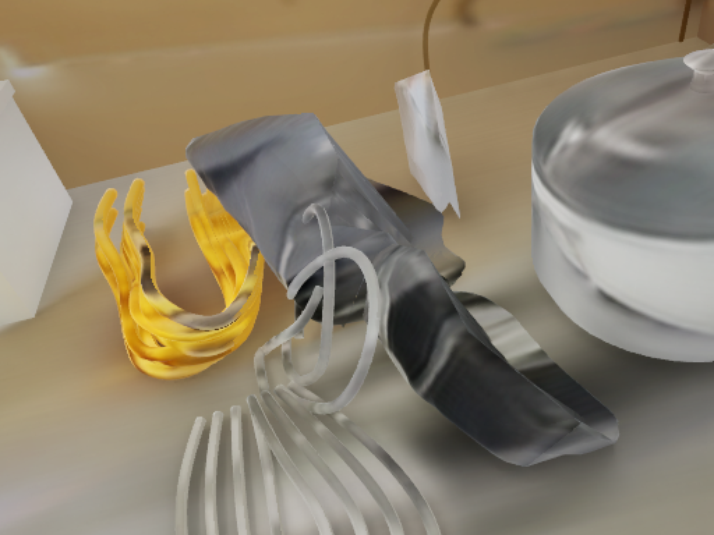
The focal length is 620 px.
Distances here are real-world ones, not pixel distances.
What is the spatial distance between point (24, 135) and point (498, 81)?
0.521 m

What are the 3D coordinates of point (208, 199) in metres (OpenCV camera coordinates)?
(-0.151, -0.069, 0.629)

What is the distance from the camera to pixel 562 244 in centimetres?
39.4

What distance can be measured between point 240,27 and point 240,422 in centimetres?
42.4

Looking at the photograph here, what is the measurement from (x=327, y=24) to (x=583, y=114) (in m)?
0.358

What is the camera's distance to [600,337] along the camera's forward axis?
0.422 m

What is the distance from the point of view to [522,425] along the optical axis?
1.114ft

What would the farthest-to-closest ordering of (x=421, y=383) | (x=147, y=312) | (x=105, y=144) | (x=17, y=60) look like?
(x=105, y=144), (x=17, y=60), (x=147, y=312), (x=421, y=383)

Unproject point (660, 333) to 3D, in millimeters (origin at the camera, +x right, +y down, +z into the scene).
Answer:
(185, 40, 378)

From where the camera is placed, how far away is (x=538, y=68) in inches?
28.72

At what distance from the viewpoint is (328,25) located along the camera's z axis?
2.161 ft

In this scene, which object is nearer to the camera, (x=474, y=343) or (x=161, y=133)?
(x=474, y=343)

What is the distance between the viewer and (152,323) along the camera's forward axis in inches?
17.69

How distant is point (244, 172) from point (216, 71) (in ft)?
0.779

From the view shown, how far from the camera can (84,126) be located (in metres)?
0.684

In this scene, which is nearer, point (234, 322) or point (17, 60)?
point (234, 322)

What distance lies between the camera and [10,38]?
2.020ft
